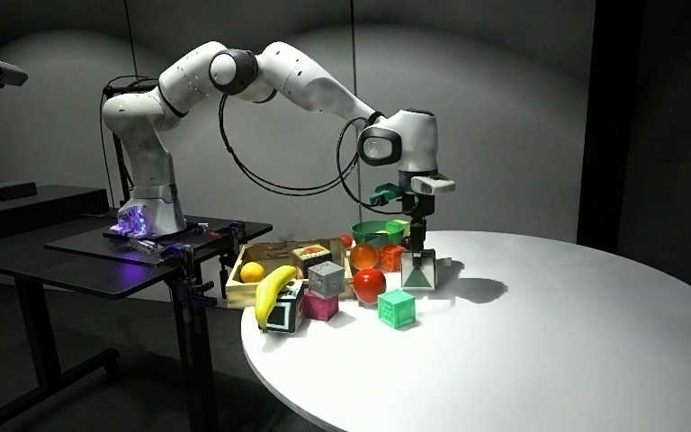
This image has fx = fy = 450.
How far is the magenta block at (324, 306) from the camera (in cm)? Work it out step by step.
True span: about 7.8 cm
Endpoints: (304, 304), (339, 309)
Span in pixels = sqrt((339 - 304)^2 + (309 - 304)^2) = 35 px
Depth = focal length * true span / span in pixels = 450 * 7.8 / 35 = 100.3 cm
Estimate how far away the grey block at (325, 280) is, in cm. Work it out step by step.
True span: about 7.4 cm
Endpoints: (308, 280), (344, 280)
Span in pixels = 344 - 308 = 36 px
Depth = focal length * true span / span in pixels = 450 * 7.4 / 36 = 92.5 cm
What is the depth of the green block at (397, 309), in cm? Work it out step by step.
True span: about 7.5 cm
Endpoints: (377, 309), (415, 309)
Span in pixels = 415 - 377 = 38 px
Depth = focal length * true span / span in pixels = 450 * 7.5 / 38 = 88.8 cm
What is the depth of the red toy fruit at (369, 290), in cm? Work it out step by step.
True span: about 7.8 cm
Endpoints: (369, 268), (369, 303)
Span in pixels = 303 - 268 = 35 px
Depth = focal length * true span / span in pixels = 450 * 7.8 / 35 = 100.3 cm
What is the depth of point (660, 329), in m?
0.83
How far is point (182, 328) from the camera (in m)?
1.34
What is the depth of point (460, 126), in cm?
201.1
